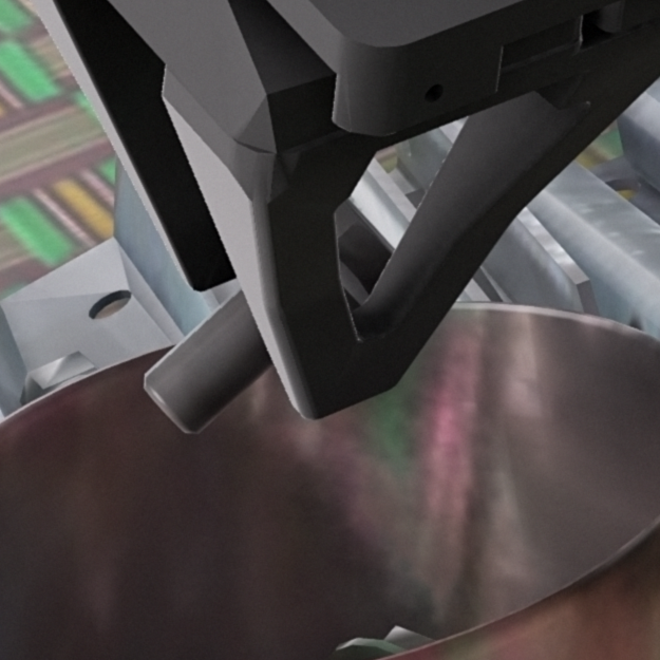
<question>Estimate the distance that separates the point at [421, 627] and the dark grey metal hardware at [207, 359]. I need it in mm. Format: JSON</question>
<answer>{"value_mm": 94}</answer>
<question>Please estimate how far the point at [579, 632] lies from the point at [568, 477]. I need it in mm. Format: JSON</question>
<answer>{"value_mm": 86}</answer>
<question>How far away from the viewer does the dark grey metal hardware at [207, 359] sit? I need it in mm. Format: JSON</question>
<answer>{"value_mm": 621}</answer>
